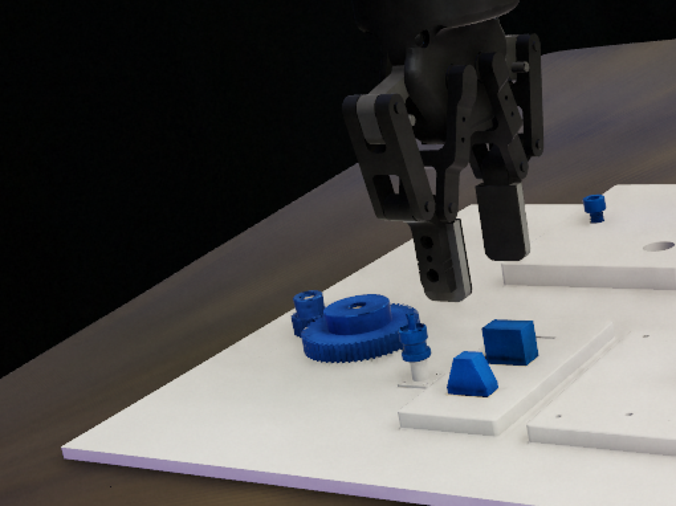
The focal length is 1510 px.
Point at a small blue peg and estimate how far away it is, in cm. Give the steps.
Position in the image: (418, 351)
Edge pixels: (408, 312), (418, 361)
Span in the image = sqrt((418 - 408)^2 + (361 - 312)^2) = 50 px
True span ≈ 2.3 cm
Depth = focal length * true span / span in the image = 1510 * 2.3 / 50 = 69.5 cm
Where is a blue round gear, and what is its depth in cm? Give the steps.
Position in the image: (374, 321)
Edge pixels: (302, 339), (418, 316)
Span in the image = sqrt((418 - 302)^2 + (339 - 316)^2) = 118 px
True span ≈ 6.0 cm
Depth = focal length * true span / span in the image = 1510 * 6.0 / 118 = 76.8 cm
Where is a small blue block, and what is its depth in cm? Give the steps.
Position in the image: (471, 382)
Edge pixels: (449, 374), (494, 374)
Span in the image = 494 - 449 = 45 px
True span ≈ 2.0 cm
Depth = focal length * true span / span in the image = 1510 * 2.0 / 45 = 67.1 cm
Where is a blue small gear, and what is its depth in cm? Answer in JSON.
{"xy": [301, 318], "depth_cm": 80.0}
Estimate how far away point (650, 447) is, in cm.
58.8
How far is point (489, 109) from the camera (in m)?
0.693
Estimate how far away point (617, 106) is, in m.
1.276
